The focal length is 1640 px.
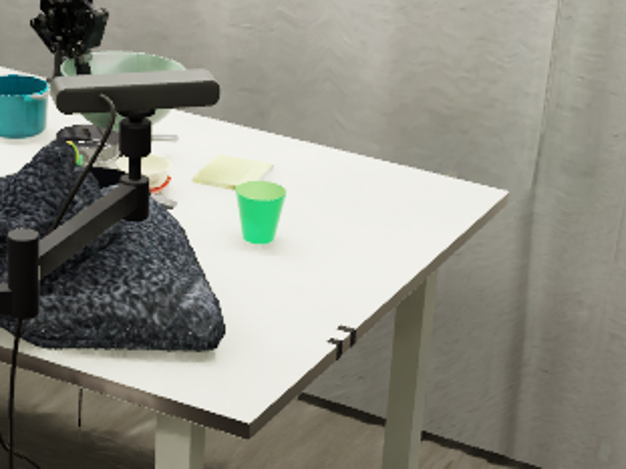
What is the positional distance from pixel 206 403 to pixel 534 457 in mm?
1439

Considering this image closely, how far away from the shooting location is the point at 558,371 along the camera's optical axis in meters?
3.269

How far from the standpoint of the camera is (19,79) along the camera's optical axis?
9.533 feet

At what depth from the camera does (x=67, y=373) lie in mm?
2141

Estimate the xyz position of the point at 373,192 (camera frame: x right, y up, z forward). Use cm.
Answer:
(10.1, 7.0, 273.6)

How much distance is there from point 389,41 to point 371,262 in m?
0.829

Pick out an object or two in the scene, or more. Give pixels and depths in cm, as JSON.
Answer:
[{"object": "teal pot", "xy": [21, 115], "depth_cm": 282.1}, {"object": "green cup", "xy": [264, 206], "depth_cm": 247.3}, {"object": "flat yellow-green block", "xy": [226, 172], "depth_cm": 275.0}]

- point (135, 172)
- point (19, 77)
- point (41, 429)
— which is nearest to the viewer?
point (135, 172)

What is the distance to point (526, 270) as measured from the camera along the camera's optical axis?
10.587 feet

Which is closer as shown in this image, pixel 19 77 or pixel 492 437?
pixel 19 77

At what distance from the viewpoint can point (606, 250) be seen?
3125 millimetres

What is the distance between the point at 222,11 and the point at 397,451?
0.988m

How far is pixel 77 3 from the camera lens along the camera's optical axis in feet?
7.330

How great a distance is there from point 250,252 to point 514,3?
2.812 feet

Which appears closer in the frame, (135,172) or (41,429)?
(135,172)

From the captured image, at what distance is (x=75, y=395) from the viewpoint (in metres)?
3.578

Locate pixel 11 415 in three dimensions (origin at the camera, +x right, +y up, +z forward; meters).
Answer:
(-0.336, -0.202, 1.861)

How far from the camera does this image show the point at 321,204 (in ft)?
8.777
